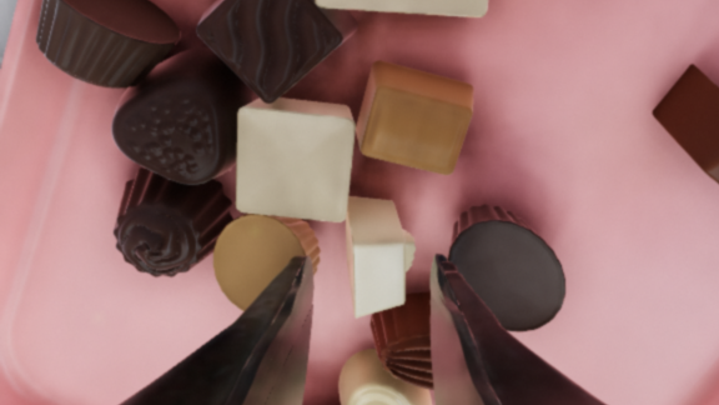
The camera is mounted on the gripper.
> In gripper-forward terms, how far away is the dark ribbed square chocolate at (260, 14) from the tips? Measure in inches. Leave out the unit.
1.2
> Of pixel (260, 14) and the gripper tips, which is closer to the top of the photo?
pixel (260, 14)
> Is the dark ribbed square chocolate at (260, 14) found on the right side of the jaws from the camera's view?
no
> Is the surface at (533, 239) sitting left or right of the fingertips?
right
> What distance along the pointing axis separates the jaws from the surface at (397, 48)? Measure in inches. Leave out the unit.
1.6
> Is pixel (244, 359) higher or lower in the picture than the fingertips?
lower
